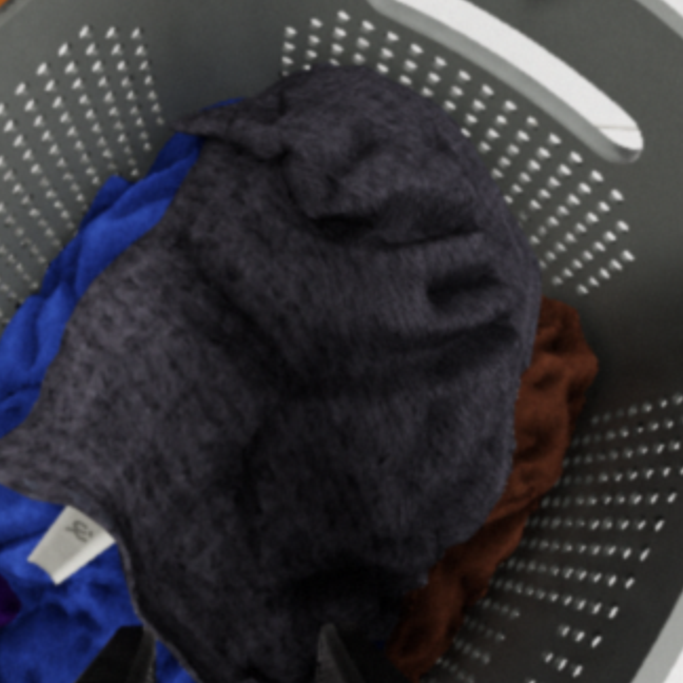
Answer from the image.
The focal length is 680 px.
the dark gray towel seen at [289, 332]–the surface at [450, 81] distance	117mm
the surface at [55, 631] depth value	246mm
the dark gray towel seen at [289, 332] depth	249mm
